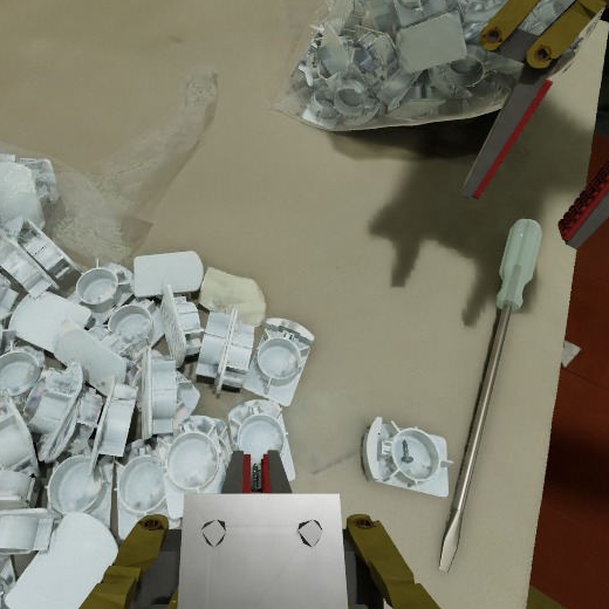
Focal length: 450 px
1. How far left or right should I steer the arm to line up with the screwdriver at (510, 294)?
Right 160 millimeters.
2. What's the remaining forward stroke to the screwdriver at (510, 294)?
84 millimeters.
